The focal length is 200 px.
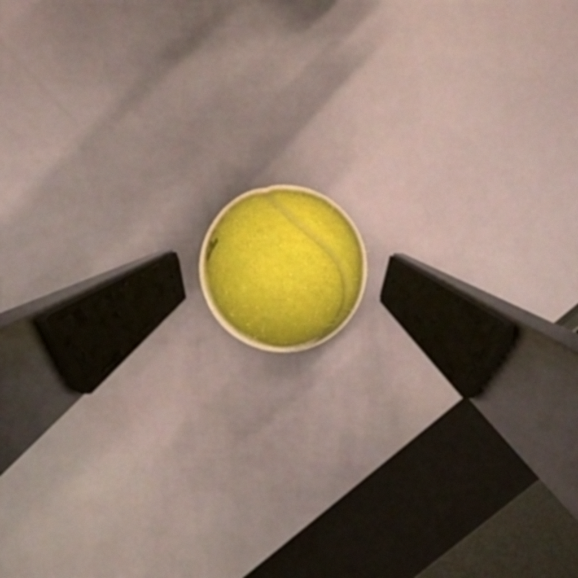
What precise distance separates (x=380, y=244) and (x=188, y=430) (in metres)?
0.17

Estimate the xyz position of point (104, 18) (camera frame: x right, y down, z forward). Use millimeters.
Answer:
(-103, -150, 113)

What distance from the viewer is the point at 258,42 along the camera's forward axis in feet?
0.38

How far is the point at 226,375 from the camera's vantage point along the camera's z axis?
0.416ft

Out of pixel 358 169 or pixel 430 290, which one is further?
pixel 358 169

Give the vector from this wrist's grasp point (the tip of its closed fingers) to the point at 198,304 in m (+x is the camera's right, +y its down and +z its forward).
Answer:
(-0.052, 0.014, 0.033)

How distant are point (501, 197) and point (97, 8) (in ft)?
0.83

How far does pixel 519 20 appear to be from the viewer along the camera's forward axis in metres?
0.12

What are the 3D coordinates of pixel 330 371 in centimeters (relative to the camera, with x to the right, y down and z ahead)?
(2.6, 5.1, 12.7)

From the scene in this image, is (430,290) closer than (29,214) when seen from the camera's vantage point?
Yes

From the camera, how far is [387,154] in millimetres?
120

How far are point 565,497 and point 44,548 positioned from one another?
0.866ft

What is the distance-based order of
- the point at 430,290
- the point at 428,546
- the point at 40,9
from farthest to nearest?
the point at 428,546, the point at 40,9, the point at 430,290

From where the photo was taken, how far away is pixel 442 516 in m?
0.33

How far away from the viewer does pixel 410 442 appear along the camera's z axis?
322 millimetres

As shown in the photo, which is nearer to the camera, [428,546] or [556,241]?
[556,241]

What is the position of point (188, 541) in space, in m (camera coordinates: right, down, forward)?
(-0.066, 0.165, 0.133)

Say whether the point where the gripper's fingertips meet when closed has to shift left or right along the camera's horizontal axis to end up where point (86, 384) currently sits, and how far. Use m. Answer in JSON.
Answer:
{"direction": "left", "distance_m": 0.045}

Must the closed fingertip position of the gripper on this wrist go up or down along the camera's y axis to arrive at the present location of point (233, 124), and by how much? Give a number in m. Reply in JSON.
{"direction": "up", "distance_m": 0.090}

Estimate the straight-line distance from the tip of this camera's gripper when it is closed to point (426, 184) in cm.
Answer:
10.5

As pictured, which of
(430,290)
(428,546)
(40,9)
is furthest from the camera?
(428,546)

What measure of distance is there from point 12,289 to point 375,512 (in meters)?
0.51

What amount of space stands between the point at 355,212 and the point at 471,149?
0.252 feet

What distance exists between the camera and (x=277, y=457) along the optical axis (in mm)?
130

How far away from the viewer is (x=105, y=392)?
0.416ft

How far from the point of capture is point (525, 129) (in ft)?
0.39

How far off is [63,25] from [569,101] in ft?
0.95
